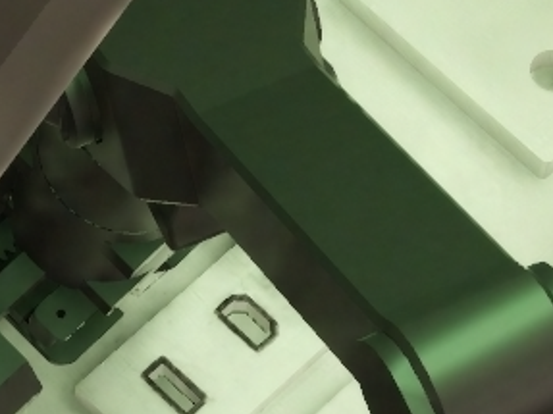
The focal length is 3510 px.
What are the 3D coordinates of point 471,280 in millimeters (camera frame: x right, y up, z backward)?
(46, -17, -833)

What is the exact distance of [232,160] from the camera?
0.90m

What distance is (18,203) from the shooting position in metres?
1.10

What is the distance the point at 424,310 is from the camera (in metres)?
0.82

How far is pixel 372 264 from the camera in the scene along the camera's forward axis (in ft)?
2.78

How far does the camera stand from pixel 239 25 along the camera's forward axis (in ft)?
3.08

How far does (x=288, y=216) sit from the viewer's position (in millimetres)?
871

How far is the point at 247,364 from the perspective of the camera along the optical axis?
1229 mm

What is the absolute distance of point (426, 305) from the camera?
2.712 ft

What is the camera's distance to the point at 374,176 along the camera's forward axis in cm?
87.7

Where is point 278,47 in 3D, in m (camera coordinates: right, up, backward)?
(0.001, 0.042, -0.931)
